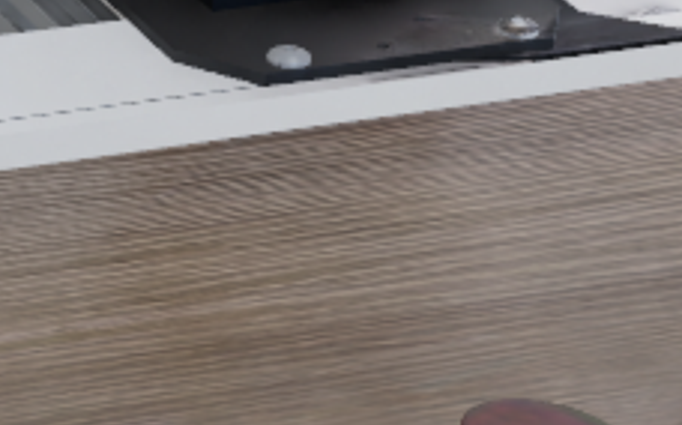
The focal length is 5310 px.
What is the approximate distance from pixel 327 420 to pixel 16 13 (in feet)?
1.124

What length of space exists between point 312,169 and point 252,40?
0.089 meters

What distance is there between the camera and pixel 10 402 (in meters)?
1.227

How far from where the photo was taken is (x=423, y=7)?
1.467 m

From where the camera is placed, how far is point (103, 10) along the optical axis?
151.6cm

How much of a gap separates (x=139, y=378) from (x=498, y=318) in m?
0.096

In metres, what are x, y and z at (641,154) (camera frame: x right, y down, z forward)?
(0.078, -0.015, 1.381)

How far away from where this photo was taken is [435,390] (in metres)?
1.249

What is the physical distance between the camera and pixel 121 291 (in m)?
1.284

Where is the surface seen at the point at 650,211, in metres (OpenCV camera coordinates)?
(0.079, 0.000, 1.349)

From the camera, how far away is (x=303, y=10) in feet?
4.787

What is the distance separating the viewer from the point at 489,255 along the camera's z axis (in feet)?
4.324

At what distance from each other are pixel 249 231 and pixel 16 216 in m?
0.058

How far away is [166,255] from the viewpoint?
51.35 inches

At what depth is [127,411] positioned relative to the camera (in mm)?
1227

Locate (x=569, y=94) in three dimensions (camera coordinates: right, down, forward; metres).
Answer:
(0.061, -0.031, 1.413)

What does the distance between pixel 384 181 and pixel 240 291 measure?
7.9 centimetres
